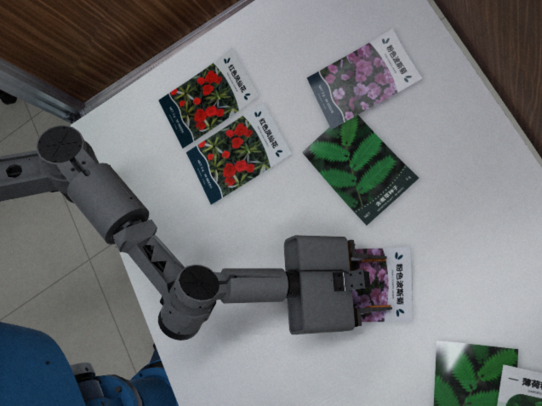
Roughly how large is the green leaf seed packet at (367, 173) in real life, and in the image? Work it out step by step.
True size ~ 17.3 cm
Edge pixels: (326, 129), (393, 202)
Apparent size = sqrt((393 - 326)**2 + (202 - 129)**2) = 99 px
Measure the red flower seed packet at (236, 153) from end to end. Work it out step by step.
True size ~ 16.9 cm
Edge pixels: (199, 178), (277, 127)
Apparent size = sqrt((277 - 199)**2 + (178 - 127)**2) = 93 px
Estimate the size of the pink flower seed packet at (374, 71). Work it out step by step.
True size ~ 17.0 cm
Edge pixels: (319, 103), (407, 53)
Apparent size = sqrt((407 - 319)**2 + (103 - 53)**2) = 101 px
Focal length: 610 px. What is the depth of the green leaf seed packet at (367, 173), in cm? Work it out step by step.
Distance from the camera = focal length * true size / apparent size = 610 * 17.3 / 99 = 106.6 cm
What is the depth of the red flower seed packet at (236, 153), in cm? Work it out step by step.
Distance from the camera = focal length * true size / apparent size = 610 * 16.9 / 93 = 110.8 cm
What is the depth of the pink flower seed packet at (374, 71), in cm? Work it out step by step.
Distance from the camera = focal length * true size / apparent size = 610 * 17.0 / 101 = 102.7 cm
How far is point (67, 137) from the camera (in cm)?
89.5
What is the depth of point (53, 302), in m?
2.027
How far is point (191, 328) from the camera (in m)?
0.823
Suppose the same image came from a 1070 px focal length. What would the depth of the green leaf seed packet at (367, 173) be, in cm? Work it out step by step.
Distance from the camera = focal length * true size / apparent size = 1070 * 17.3 / 99 = 187.0 cm
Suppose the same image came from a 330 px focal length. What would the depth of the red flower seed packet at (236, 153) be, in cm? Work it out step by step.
Distance from the camera = focal length * true size / apparent size = 330 * 16.9 / 93 = 60.0 cm
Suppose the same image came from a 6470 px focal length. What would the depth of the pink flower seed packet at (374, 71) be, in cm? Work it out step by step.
Distance from the camera = focal length * true size / apparent size = 6470 * 17.0 / 101 = 1089.0 cm
